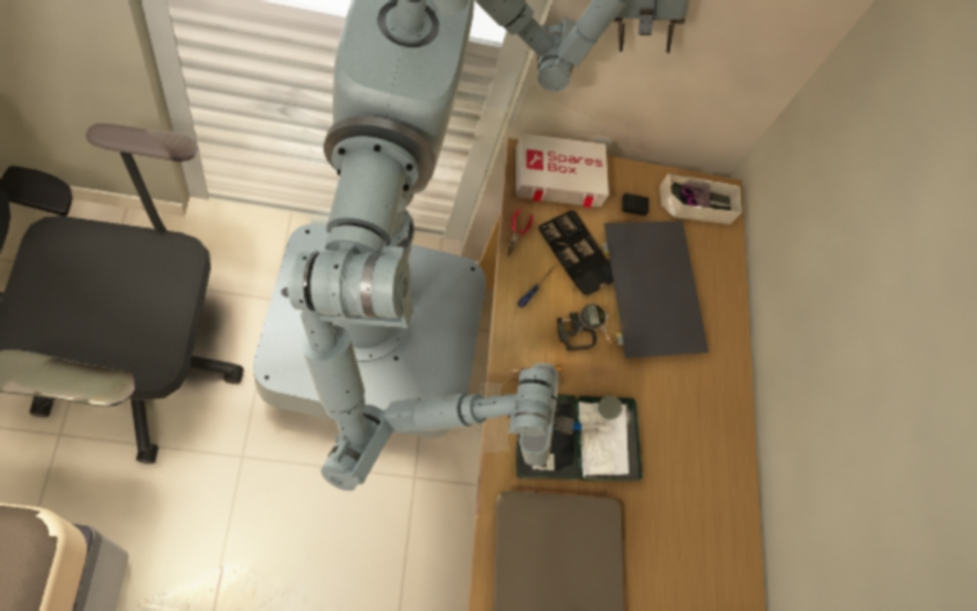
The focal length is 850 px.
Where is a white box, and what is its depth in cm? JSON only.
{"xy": [586, 181], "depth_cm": 196.9}
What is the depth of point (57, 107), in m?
2.20
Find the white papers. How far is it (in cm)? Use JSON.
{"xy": [600, 463], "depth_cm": 174.9}
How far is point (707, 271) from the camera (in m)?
2.00
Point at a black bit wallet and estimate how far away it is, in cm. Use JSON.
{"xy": [585, 260], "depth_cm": 194.6}
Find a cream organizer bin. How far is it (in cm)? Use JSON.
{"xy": [724, 217], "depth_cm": 203.9}
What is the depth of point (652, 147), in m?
2.16
